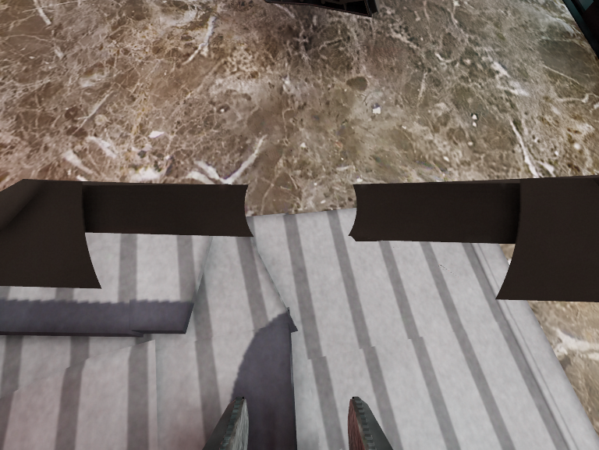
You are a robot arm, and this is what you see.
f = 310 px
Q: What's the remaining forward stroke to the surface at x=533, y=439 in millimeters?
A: 17 mm
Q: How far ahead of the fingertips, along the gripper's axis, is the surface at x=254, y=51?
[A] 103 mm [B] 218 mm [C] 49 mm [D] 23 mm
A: [B]
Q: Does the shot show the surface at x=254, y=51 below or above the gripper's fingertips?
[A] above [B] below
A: [A]
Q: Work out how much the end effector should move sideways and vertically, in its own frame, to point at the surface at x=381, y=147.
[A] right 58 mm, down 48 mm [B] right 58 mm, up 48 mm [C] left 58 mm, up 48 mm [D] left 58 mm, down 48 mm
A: [B]
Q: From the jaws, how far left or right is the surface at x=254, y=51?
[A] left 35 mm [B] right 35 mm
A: [A]
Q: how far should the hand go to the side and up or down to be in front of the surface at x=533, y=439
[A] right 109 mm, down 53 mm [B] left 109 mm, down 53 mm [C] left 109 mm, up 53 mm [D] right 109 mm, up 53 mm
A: [A]
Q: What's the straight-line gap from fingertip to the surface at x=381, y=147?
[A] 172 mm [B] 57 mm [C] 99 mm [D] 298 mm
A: [A]
